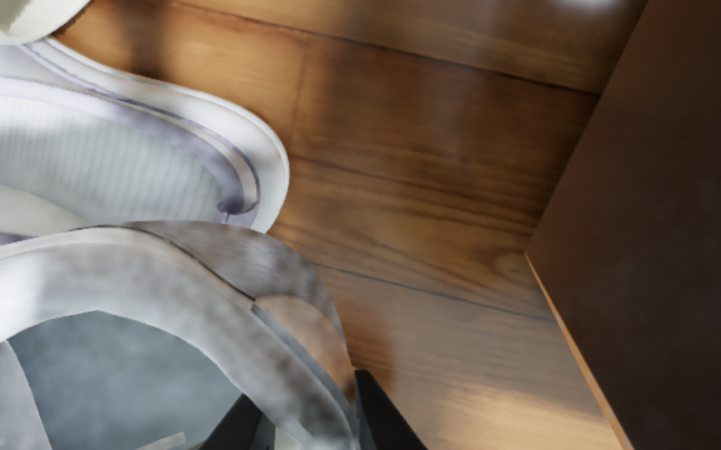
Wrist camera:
1. how far is it the surface at (192, 179) to the surface at (319, 288)
Around 15.1 cm, point to point.
2. Does the surface at (319, 288) appear closer to the camera than the surface at (606, 153) in this picture?
yes
3. What's the distance to the surface at (192, 179) from the camera position?
24.9 cm from the camera.
4. Estimate the distance that separates the surface at (606, 153) and the surface at (118, 196).
roughly 22.7 cm
5. Camera distance of the surface at (118, 196)?
The camera is 25.1 cm from the surface at (118, 196).
6. Does the camera see the surface at (73, 378) at a greater distance than the surface at (247, 365)?
yes
7. What's the depth to the surface at (89, 340)?
Looks like 13.0 cm.
